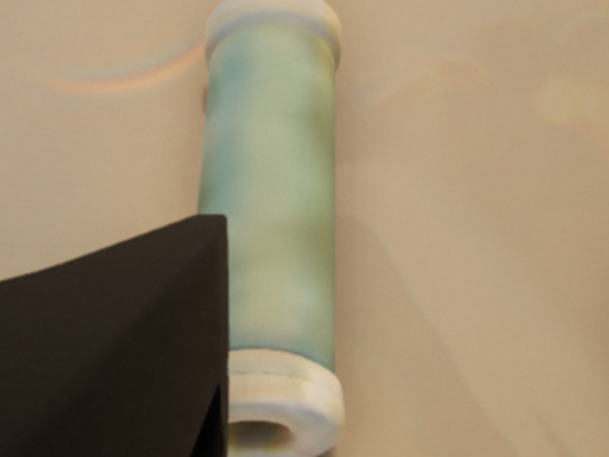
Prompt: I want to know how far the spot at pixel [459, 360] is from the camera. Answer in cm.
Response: 12.1 cm, roughly.

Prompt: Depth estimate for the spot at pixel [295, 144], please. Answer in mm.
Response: It's 116 mm away.

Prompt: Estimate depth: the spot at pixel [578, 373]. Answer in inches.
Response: That's 4.8 in.

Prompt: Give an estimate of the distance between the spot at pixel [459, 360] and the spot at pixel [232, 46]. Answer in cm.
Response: Approximately 4.7 cm.

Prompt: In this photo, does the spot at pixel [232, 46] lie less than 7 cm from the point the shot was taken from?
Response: No

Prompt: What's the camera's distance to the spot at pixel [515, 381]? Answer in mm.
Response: Close to 120 mm.

